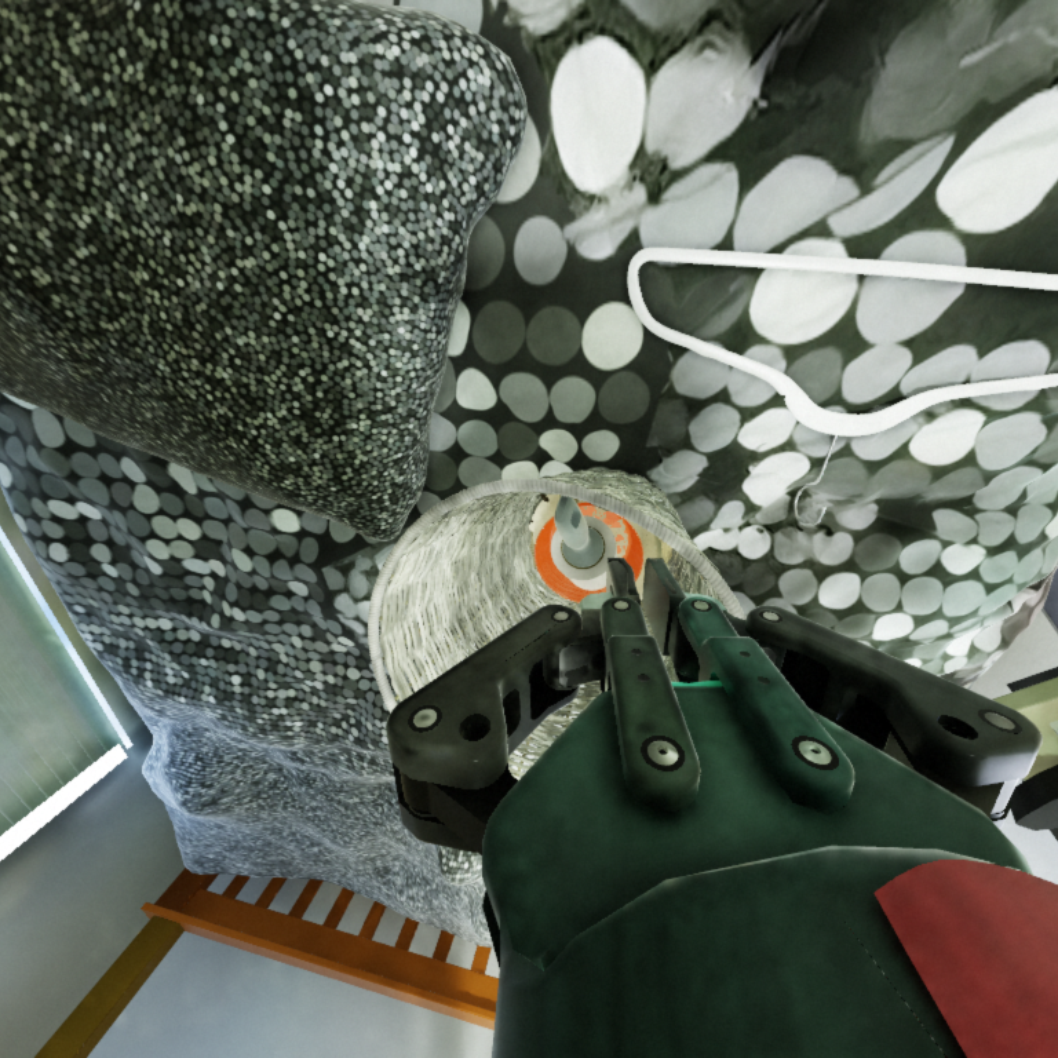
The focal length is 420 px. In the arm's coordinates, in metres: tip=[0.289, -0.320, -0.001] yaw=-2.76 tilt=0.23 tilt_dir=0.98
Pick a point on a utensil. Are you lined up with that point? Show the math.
Utensil: at (579, 539)
Going straight down, the gripper lands at: (637, 510)
Gap right in the picture ~ -0.038 m
Gap up in the picture ~ -0.049 m
Picture right, in the arm's axes = (cos(yaw), sin(yaw)) = (cos(-2.76), sin(-2.76)) = (-0.928, -0.372)
Picture up, in the arm's axes = (-sin(yaw), cos(yaw)) = (0.372, -0.928)
Move = gap right * picture right + gap up * picture up = -0.038 * (-0.928, -0.372) + (-0.049) * (0.372, -0.928) = (0.017, 0.060) m
Goal = tip + move = (0.289, -0.320) + (0.017, 0.060) = (0.306, -0.260) m
Length of the move = sqrt(0.017**2 + 0.060**2) = 0.062 m
Lined up (within 0.02 m)? 0.062 >= 0.02, so no
